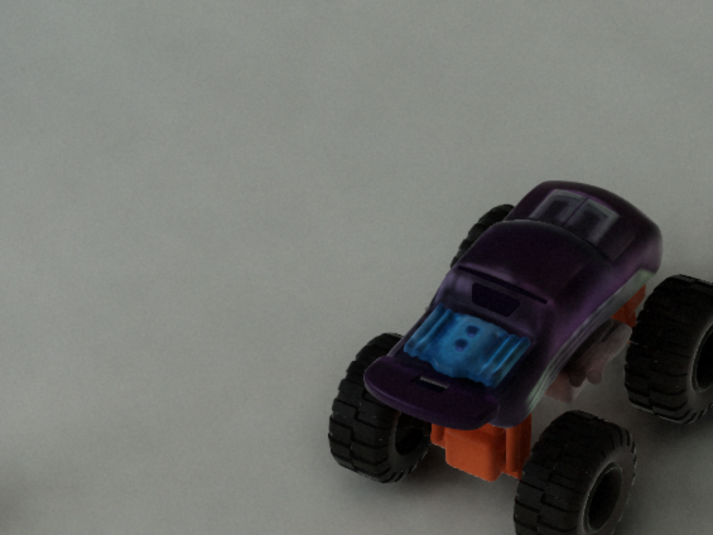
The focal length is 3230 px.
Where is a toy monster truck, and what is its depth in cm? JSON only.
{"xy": [471, 386], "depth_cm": 56.7}
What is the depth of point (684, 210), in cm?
65.9
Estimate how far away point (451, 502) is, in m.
0.606
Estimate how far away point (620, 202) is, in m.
0.600
